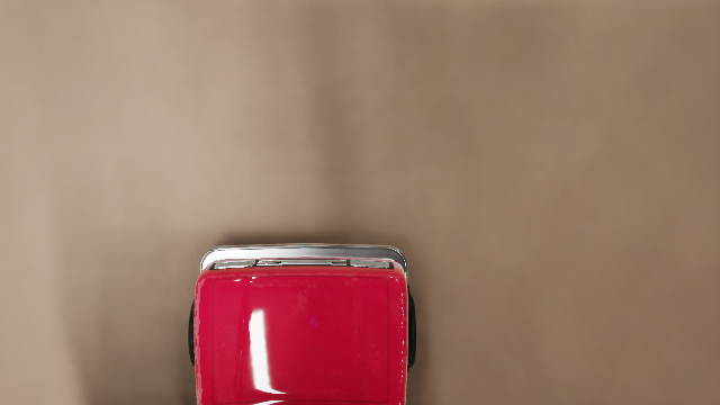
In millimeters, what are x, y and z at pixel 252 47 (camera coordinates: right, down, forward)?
(-24, -35, 160)

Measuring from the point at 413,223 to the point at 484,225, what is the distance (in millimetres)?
17

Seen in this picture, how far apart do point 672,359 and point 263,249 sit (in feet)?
0.338

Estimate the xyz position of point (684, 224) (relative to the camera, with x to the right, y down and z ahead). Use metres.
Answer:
(0.078, 0.005, 0.171)

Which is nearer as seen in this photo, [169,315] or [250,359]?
[250,359]

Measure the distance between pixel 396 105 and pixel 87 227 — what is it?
0.076m

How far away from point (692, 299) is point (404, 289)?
78mm

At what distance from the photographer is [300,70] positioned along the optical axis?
0.161 metres

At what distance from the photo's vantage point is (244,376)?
0.460 ft

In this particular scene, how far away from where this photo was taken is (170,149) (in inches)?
6.32

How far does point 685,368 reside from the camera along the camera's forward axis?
173 mm

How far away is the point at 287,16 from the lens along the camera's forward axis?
160 millimetres

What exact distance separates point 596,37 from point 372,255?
7.4 centimetres

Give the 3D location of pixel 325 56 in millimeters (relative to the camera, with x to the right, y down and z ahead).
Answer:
(-8, -33, 162)

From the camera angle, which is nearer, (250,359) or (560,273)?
(250,359)

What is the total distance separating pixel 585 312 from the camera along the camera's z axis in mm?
170

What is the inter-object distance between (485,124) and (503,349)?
54mm

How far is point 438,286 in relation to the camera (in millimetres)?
167

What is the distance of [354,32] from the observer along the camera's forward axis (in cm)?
16.2

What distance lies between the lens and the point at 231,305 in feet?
0.463
